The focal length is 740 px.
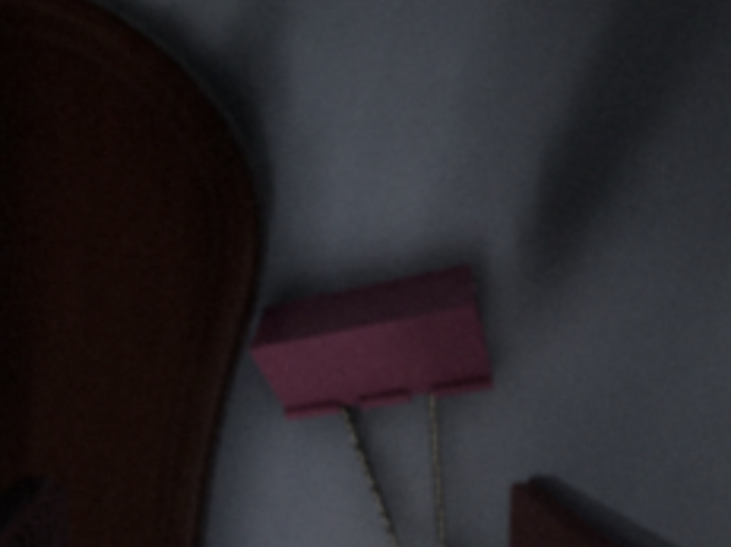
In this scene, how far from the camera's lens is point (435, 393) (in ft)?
0.58

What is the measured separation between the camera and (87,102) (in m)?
0.18

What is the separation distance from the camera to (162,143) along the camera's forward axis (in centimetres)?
17.7

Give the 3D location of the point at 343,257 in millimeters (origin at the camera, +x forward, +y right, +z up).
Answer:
(181, -6, 3)

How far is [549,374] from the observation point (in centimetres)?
18.0

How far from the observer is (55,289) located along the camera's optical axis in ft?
0.61

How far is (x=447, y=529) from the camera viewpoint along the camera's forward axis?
7.45 inches

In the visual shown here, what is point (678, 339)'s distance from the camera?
6.90 inches

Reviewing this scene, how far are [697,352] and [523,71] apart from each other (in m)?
0.07

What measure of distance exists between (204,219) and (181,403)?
4.8cm

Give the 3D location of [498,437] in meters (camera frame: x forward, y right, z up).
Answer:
(0.184, 0.031, -0.041)

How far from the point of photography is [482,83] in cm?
17.1
